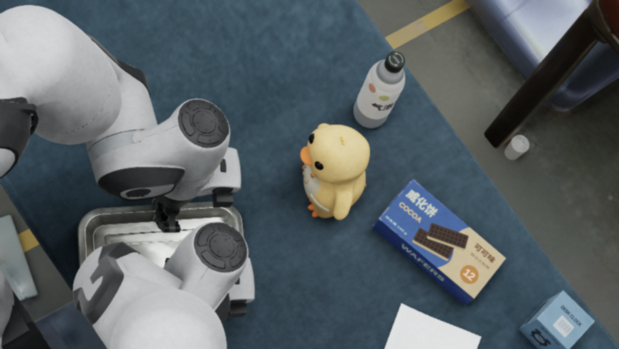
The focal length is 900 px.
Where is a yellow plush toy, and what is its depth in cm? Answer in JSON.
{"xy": [345, 161], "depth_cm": 137.0}
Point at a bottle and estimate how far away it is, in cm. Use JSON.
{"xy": [388, 92], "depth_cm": 146.7}
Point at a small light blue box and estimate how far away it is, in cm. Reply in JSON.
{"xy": [558, 312], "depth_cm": 148.1}
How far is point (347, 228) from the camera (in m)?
1.539
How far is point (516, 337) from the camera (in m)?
1.542
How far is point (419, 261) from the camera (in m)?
1.523
